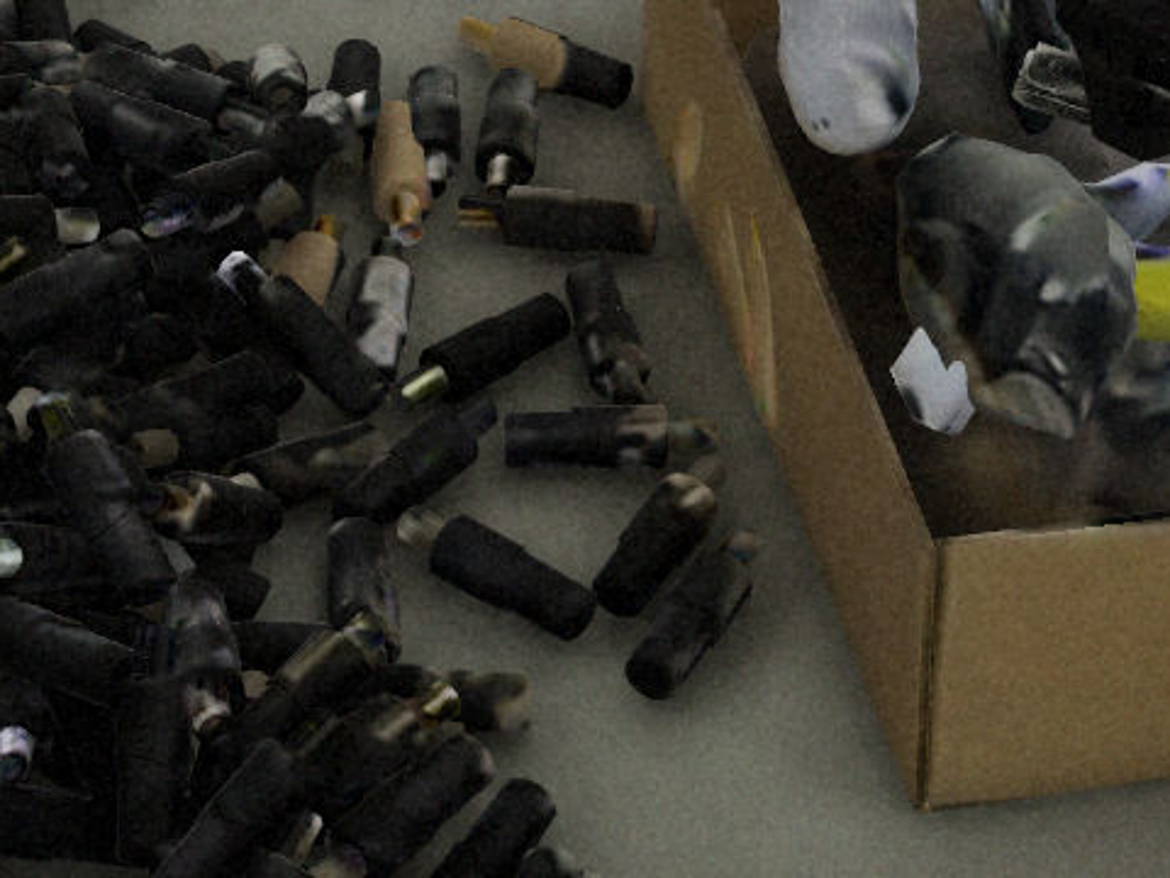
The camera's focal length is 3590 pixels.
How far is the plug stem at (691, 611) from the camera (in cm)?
89.8
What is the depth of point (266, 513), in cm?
91.3
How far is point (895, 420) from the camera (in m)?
0.887
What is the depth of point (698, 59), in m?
1.010
